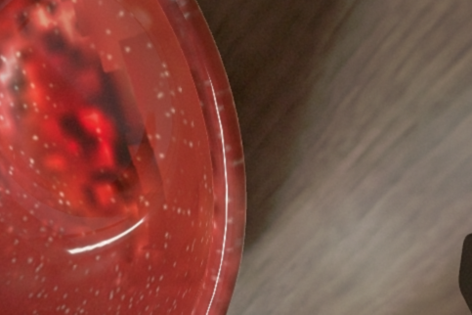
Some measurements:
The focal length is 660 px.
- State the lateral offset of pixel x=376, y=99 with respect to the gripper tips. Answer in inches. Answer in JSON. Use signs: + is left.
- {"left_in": -2}
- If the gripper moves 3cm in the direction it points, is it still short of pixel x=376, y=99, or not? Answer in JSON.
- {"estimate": true}
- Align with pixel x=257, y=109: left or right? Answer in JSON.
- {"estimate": "right"}
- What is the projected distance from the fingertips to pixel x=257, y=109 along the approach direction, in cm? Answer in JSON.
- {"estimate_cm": 8}
